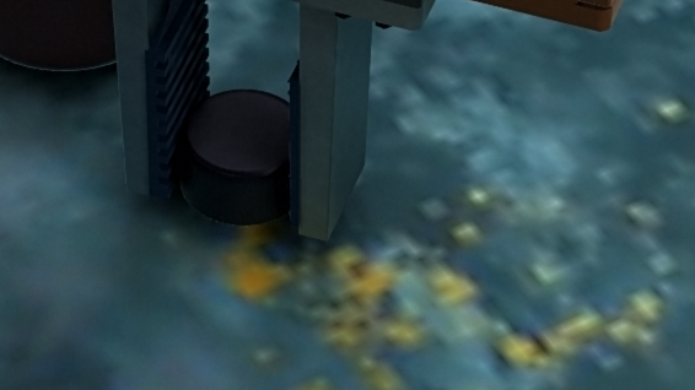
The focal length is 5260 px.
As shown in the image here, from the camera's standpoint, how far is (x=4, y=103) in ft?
3.52

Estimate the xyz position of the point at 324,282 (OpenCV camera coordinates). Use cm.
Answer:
(-0.4, 1.7, 103.9)

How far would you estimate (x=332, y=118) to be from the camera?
101.3cm

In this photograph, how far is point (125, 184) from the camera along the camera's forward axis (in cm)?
105.7

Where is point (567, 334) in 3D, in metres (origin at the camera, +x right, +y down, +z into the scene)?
(0.043, 0.027, 1.030)

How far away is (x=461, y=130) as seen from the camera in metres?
1.07

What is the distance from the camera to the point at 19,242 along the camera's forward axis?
41.18 inches

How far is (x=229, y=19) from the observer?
109.1 centimetres

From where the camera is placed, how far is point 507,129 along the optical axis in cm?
107.0

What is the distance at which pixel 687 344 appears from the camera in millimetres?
1029

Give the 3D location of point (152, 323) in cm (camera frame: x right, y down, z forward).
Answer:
(-3.8, 2.5, 103.1)

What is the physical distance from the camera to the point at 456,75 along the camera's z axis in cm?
108.1
